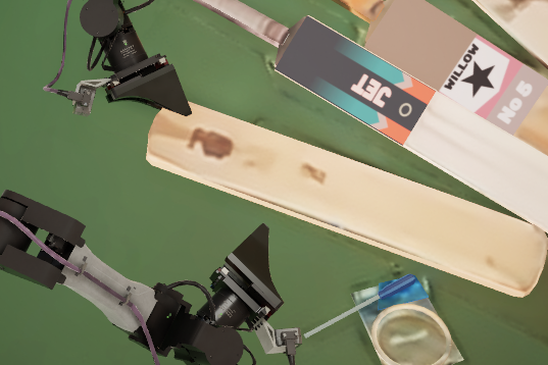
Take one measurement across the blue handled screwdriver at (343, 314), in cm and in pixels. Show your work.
Physical span ≈ 18.2 cm
Endpoints: (304, 336), (414, 277)
Apparent span = √((414 − 304)² + (336 − 277)²) = 125 px
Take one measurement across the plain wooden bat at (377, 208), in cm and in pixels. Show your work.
Physical span ≈ 61.3 cm
Endpoints: (151, 127), (542, 267)
Apparent span = √((542 − 151)² + (267 − 127)²) = 415 px
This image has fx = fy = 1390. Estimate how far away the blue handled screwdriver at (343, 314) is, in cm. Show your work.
Distance from the camera = focal length × physical span / apparent span = 1390 × 18.2 / 125 = 202.4 cm
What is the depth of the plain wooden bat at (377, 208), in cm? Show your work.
Distance from the camera = focal length × physical span / apparent span = 1390 × 61.3 / 415 = 205.3 cm
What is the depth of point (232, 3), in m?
2.155
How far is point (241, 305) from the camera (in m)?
1.930
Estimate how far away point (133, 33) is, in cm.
208.4
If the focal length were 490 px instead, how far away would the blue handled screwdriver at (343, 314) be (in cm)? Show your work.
Distance from the camera = focal length × physical span / apparent span = 490 × 18.2 / 125 = 71.3 cm
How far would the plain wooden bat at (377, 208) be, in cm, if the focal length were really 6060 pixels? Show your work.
Distance from the camera = focal length × physical span / apparent span = 6060 × 61.3 / 415 = 895.1 cm
